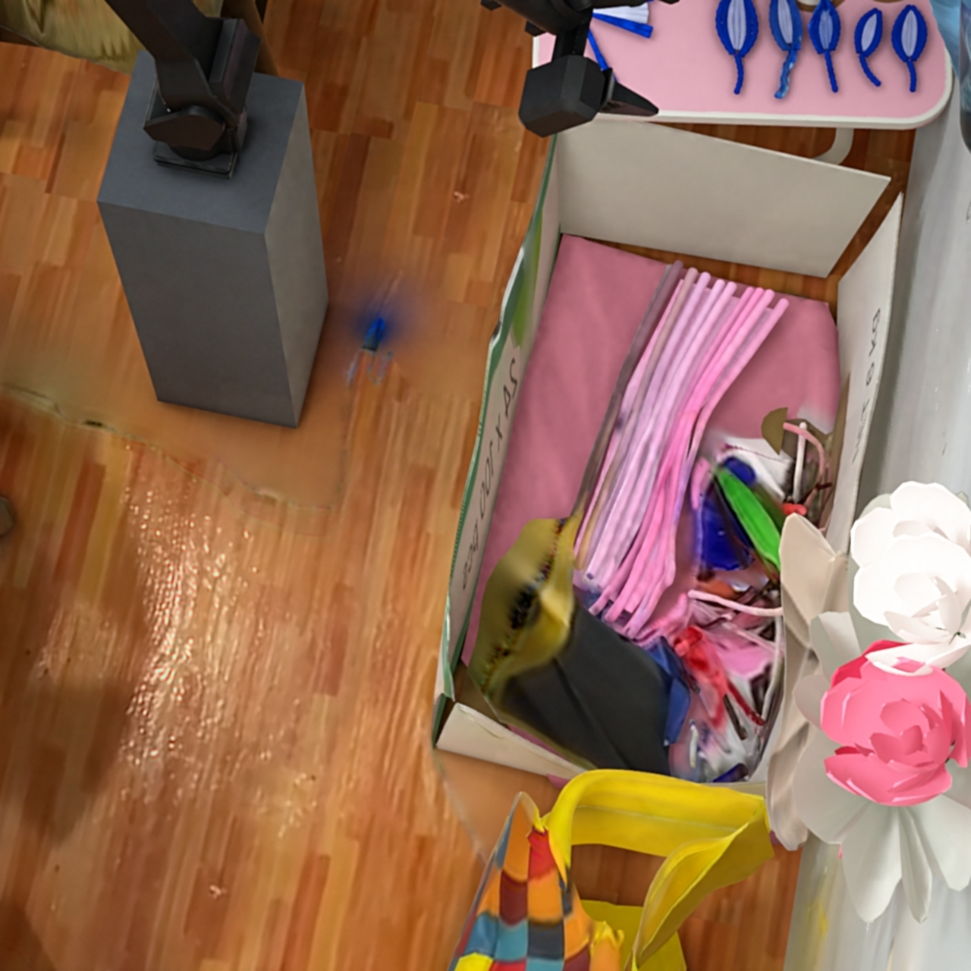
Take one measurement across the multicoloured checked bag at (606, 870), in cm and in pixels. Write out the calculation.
Actual span ≈ 25.0 cm
Opposite edges: (483, 870), (756, 870)
Span in pixels = 756 - 483 = 273 px
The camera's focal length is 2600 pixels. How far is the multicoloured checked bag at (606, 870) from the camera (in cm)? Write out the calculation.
Depth = focal length × actual span / span in pixels = 2600 × 25.0 / 273 = 238.1 cm
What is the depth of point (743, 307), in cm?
251.4
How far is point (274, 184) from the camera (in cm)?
211.9
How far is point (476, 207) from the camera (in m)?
2.63
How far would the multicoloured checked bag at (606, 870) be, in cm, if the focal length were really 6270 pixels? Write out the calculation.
Depth = focal length × actual span / span in pixels = 6270 × 25.0 / 273 = 574.2 cm
